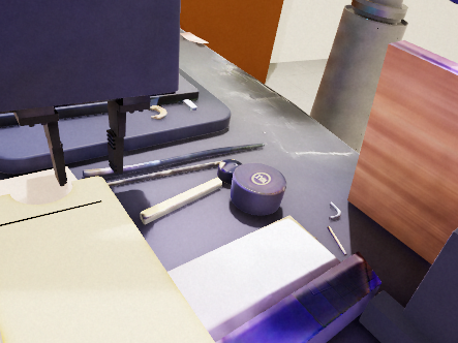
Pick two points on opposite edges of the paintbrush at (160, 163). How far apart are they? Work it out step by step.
True size: about 20.5 cm
Edges: (82, 176), (263, 146)
Apparent size = sqrt((263 - 82)^2 + (176 - 146)^2) = 183 px
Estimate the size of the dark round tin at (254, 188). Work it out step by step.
True size: about 5.1 cm
Edges: (231, 184), (284, 193)
Apparent size = sqrt((284 - 231)^2 + (193 - 184)^2) = 54 px
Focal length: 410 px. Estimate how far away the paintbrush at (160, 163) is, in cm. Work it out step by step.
Depth = focal length * true size / apparent size = 410 * 20.5 / 183 = 45.9 cm
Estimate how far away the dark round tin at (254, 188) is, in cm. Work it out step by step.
Depth = focal length * true size / apparent size = 410 * 5.1 / 54 = 38.7 cm
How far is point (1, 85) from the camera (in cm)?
27.0
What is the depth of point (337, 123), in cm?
109.8
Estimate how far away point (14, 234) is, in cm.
29.2
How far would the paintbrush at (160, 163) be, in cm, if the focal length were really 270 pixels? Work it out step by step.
Depth = focal length * true size / apparent size = 270 * 20.5 / 183 = 30.2 cm
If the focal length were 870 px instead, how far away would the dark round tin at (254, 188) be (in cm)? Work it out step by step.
Depth = focal length * true size / apparent size = 870 * 5.1 / 54 = 82.2 cm
